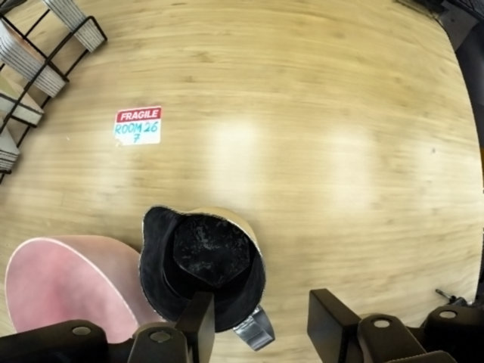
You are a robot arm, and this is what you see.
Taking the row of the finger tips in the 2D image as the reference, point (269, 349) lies below it.
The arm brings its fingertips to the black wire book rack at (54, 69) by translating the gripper 0.20 m left, 0.18 m up and 0.06 m forward.
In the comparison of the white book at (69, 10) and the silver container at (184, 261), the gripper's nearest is the silver container.
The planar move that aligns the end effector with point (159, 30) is 0.10 m left and 0.24 m up.
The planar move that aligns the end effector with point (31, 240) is 0.14 m left and 0.02 m up.
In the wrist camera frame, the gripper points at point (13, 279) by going down.
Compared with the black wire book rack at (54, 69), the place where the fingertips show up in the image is lower.
